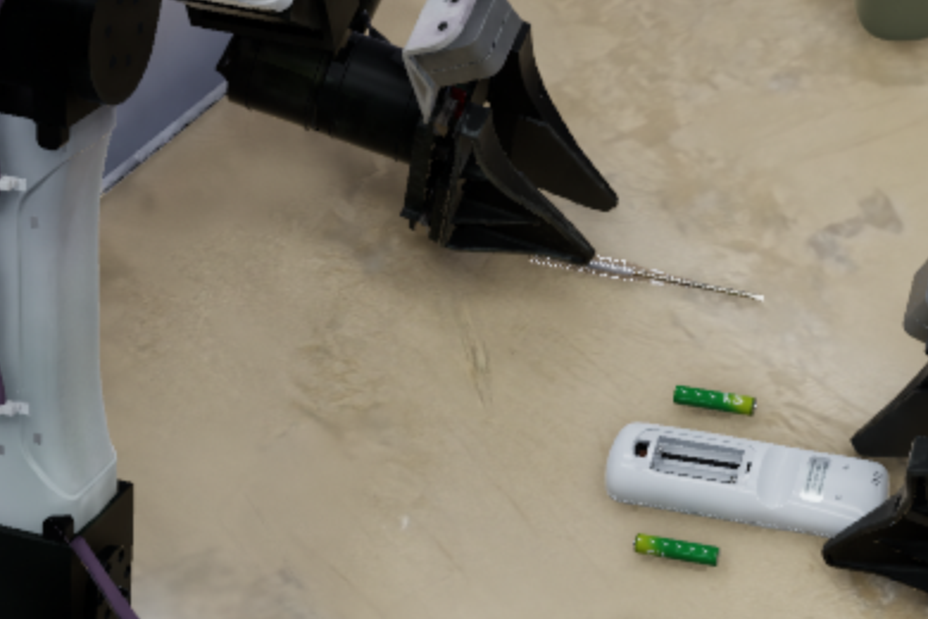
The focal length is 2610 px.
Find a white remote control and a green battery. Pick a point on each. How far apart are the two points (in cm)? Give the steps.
White remote control: at (698, 470), depth ≈ 134.4 cm
Green battery: at (665, 546), depth ≈ 131.9 cm
Difference across the image ≈ 4.1 cm
Depth difference = 134.4 − 131.9 = 2.5 cm
Straight-line distance = √(difference across the image² + depth difference²) = √(4.1² + 2.5²) = 4.8 cm
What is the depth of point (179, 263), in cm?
145.6
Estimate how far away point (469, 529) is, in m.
1.343
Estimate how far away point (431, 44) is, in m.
1.272
